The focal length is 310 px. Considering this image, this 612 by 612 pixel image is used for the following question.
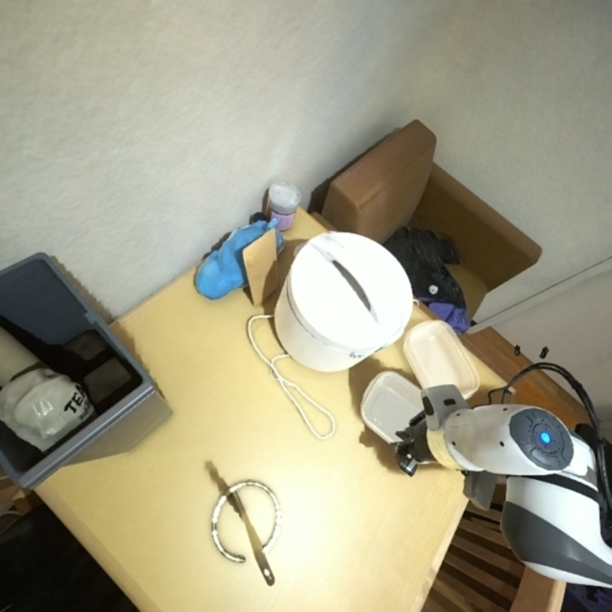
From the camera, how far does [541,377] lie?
1.901 metres

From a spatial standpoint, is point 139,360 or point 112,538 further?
point 139,360

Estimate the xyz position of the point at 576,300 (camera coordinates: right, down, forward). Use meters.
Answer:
(1.324, -0.026, 1.519)

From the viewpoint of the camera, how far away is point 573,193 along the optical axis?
1142 mm

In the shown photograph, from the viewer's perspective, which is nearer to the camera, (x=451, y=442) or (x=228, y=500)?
(x=451, y=442)

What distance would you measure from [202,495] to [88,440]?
37.8 cm

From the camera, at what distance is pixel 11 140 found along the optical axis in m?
0.341

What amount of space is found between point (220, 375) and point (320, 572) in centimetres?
44.3

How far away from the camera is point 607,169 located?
104.1cm

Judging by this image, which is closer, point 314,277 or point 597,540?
point 597,540

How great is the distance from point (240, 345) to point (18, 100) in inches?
21.78

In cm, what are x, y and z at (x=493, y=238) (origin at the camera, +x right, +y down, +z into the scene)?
(81.9, -29.4, 135.1)

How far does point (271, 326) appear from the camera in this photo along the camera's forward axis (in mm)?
798

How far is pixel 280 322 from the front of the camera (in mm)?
702

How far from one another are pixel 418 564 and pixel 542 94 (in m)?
1.417

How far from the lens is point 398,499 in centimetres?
69.9

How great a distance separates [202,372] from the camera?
71.3cm
